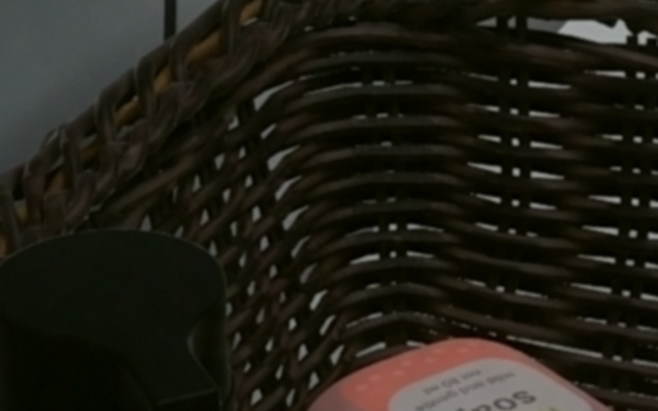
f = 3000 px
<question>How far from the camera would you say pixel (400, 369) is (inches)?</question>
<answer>Approximately 22.6 inches.</answer>
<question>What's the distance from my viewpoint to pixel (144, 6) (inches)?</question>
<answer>Approximately 22.9 inches.</answer>
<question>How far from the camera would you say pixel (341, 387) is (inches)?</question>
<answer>Approximately 22.5 inches.</answer>
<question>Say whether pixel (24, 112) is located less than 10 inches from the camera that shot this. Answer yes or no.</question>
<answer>No.</answer>
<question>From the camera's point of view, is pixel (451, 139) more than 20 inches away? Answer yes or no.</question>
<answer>Yes.</answer>
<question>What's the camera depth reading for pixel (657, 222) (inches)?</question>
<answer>Approximately 23.6 inches.</answer>
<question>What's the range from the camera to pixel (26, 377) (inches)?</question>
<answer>Approximately 14.8 inches.</answer>
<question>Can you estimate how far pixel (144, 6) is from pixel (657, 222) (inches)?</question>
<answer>Approximately 4.4 inches.</answer>
